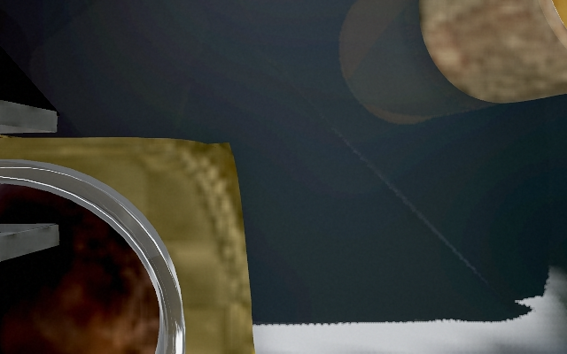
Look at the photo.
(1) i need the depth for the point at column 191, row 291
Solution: 19.3 centimeters
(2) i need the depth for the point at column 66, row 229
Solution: 17.0 centimeters
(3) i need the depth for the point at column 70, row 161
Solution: 18.9 centimeters
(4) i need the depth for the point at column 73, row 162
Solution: 18.9 centimeters
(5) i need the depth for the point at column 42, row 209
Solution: 17.1 centimeters
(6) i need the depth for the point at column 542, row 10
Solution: 18.6 centimeters
